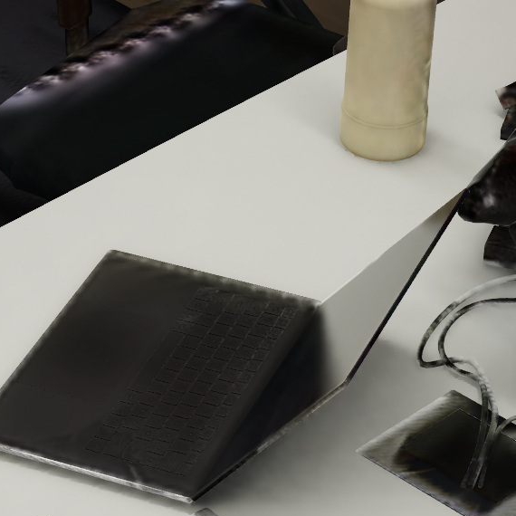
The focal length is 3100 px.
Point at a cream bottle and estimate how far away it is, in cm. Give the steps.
Pixel: (397, 32)
Edge pixels: (345, 75), (429, 82)
Size in pixels = √((429 − 345)² + (82 − 75)²) = 84 px
Physical size ≈ 8.9 cm
Depth = focal length × physical size / size in pixels = 3100 × 8.9 / 84 = 328.5 cm
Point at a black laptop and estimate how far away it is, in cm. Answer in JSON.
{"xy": [167, 392], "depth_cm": 292.8}
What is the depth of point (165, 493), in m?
2.805
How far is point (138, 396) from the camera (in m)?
2.922
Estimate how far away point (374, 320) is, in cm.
276.5
